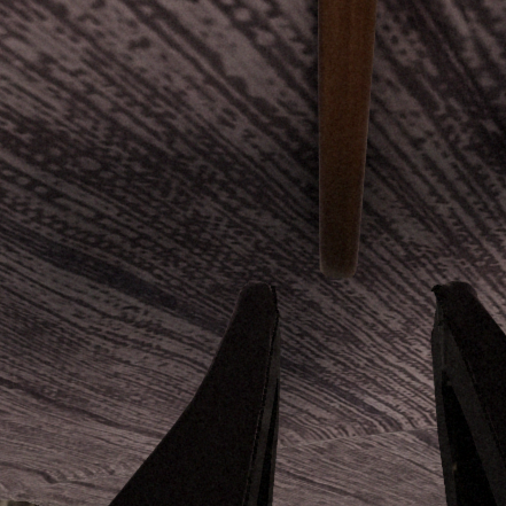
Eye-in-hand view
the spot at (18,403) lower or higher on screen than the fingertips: lower
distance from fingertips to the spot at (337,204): 1.6 cm
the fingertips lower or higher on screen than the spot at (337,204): lower
